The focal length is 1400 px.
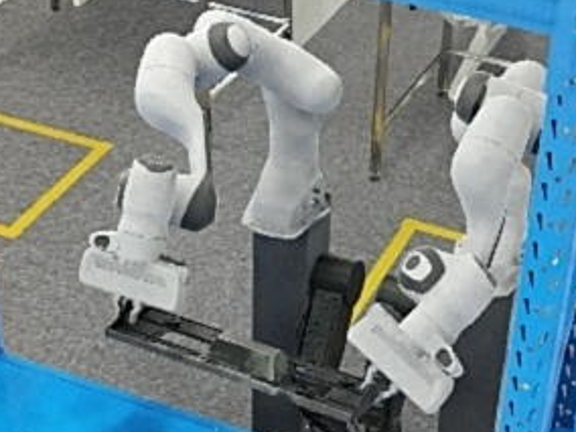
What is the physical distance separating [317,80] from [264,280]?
58.5 centimetres

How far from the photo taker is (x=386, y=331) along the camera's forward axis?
93.44 inches

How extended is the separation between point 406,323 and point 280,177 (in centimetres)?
90.6

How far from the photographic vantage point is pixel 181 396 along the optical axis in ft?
12.860

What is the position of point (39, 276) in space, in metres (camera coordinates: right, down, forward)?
(-0.770, 0.190, 4.375)

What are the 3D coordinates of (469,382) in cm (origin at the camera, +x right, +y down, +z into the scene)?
(42.7, 39.0, 326.2)

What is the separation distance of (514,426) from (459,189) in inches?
29.82

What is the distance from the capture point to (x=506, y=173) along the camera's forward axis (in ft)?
8.093

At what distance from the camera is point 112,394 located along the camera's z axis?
2.722 metres

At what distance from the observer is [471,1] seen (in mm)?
1527

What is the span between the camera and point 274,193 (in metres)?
3.179

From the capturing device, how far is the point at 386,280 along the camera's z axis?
327.8 cm

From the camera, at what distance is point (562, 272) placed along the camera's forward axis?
65.18 inches

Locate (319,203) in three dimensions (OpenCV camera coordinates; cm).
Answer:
(7.4, -2.8, 327.1)

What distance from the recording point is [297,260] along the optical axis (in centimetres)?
329.4

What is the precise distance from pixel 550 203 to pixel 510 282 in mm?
1439
